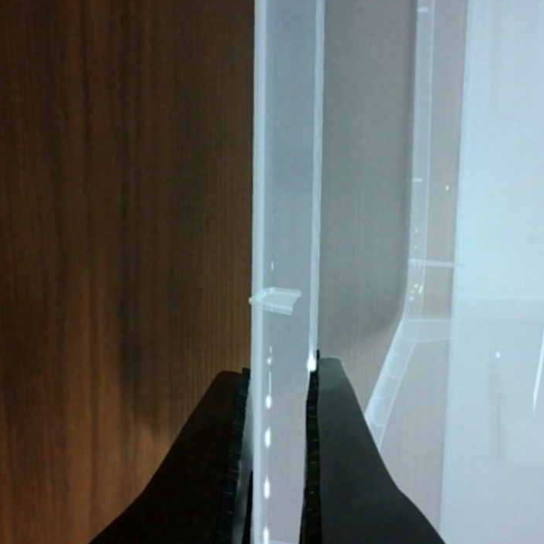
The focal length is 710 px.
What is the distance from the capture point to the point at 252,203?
0.189m

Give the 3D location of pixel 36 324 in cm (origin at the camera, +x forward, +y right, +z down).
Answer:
(11.7, -3.8, 0.9)

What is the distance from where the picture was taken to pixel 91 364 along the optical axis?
0.131 metres

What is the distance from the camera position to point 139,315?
0.473 ft

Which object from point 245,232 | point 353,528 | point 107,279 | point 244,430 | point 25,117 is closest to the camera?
point 353,528

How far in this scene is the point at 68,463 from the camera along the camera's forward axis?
12.8 cm

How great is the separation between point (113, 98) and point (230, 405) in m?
0.069

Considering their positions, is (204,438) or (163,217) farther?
(163,217)

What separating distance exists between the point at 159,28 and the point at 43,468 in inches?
3.39

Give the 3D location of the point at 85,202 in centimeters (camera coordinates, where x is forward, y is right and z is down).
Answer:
(12.6, -3.3, -1.2)

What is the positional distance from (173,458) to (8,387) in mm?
50

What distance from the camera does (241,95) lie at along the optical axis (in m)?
0.178

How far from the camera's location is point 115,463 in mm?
141

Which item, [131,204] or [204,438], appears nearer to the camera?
[204,438]

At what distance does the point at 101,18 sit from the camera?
125 mm

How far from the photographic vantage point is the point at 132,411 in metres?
0.145

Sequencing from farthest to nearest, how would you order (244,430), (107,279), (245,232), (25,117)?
1. (245,232)
2. (107,279)
3. (25,117)
4. (244,430)

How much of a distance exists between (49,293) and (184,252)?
0.143 ft

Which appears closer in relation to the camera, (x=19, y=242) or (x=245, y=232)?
(x=19, y=242)

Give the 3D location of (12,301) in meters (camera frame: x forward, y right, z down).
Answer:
(0.111, -0.040, 0.005)

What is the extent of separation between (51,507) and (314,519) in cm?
7.9

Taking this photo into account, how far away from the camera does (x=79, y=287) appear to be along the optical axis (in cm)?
12.6

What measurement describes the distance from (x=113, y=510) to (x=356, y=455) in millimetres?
86
